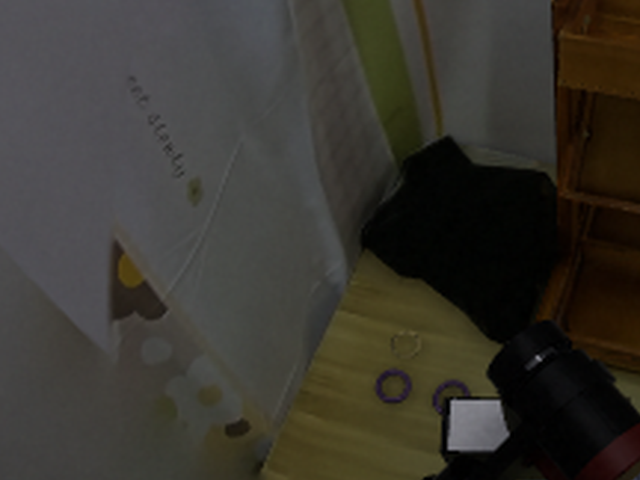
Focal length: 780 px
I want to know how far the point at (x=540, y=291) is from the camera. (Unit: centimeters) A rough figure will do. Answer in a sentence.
The image puts the point at (x=540, y=291) at a depth of 88 cm.
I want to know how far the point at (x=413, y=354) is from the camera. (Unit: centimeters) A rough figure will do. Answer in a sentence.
The image puts the point at (x=413, y=354) at a depth of 90 cm.
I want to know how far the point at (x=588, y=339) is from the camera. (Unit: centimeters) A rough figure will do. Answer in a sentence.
The image puts the point at (x=588, y=339) at a depth of 81 cm.
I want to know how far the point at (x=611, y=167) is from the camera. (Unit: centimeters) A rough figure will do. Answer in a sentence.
The image puts the point at (x=611, y=167) at a depth of 75 cm.
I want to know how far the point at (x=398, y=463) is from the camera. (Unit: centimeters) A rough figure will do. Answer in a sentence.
The image puts the point at (x=398, y=463) at a depth of 83 cm.
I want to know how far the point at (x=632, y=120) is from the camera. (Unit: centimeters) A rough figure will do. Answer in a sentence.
The image puts the point at (x=632, y=120) at a depth of 74 cm.
